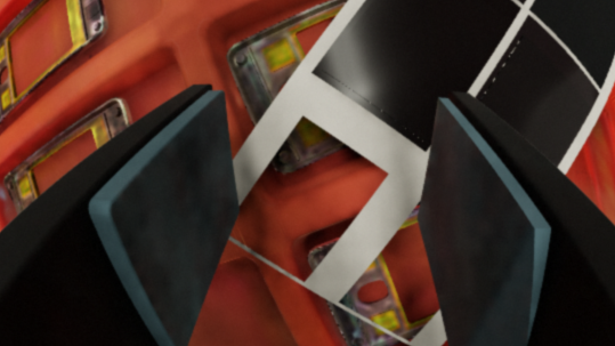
The gap from the gripper tips to the spot at [340, 198] is around 0.04m.
Relative to my fingers, the spot at [402, 324] is on my right.
The up/down offset of the spot at [402, 324] from the tool axis, in the end effector's frame, is 0.08m down.
